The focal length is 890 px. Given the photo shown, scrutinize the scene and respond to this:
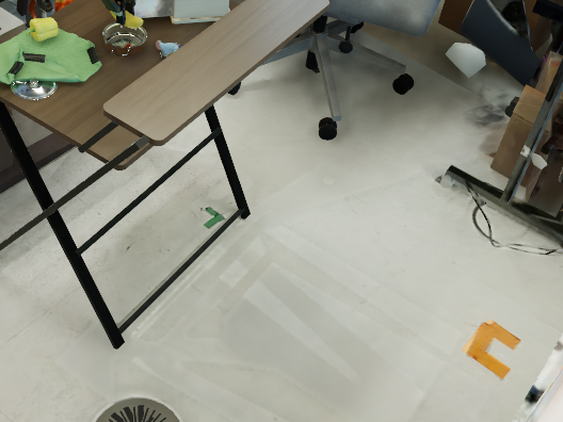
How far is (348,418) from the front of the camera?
226.8 centimetres

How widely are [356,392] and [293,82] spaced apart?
1.245 metres

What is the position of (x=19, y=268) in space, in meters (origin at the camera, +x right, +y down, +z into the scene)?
(-0.723, 0.158, 2.457)

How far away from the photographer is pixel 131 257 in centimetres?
253.0

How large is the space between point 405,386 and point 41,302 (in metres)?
1.000

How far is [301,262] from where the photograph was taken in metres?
2.594

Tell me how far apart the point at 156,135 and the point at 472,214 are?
141.7 cm

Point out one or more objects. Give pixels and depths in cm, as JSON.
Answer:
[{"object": "green towel", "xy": [70, 55], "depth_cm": 200.3}, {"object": "silver pot lid", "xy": [32, 90], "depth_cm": 190.7}, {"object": "yellow pepper", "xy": [38, 33], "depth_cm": 199.5}]

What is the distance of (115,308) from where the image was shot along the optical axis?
2.406 m

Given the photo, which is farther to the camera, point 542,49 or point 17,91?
point 542,49

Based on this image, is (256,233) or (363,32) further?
(363,32)

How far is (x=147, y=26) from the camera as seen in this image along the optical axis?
2.116 meters

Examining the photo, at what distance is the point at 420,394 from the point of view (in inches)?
92.19

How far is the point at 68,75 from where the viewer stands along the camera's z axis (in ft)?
6.363

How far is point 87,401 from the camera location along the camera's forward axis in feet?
7.250

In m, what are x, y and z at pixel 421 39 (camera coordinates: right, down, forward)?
(0.534, -0.651, 3.403)

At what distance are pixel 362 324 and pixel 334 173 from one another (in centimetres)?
58.7

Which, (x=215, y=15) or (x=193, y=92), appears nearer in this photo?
(x=193, y=92)
